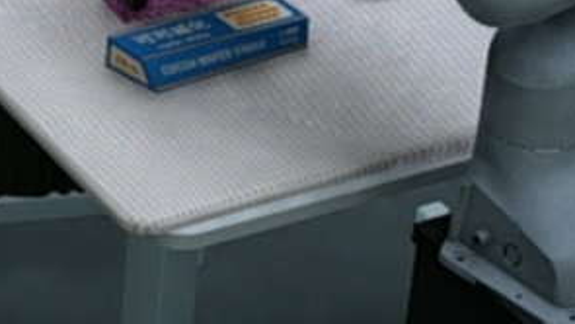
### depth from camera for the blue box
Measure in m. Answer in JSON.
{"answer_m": 3.2}

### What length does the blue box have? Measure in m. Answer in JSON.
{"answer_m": 0.2}

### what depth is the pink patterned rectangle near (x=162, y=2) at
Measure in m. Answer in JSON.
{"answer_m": 3.3}

